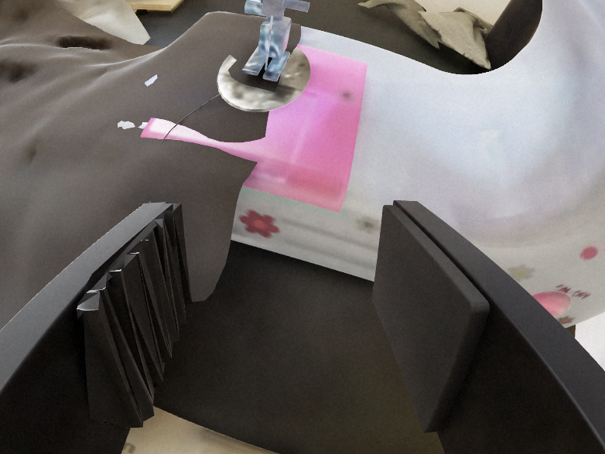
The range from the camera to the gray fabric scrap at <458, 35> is 32.3 cm.
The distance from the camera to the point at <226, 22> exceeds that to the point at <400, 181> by 3.9 cm.
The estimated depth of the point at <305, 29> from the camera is 18.7 cm.
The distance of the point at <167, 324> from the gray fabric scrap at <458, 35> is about 40.4 cm.
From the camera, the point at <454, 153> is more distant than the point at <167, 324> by 8.3 cm.
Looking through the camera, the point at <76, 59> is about 20.6 cm away.
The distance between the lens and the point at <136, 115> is 13.1 cm.
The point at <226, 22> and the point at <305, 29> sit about 4.6 cm from each other.
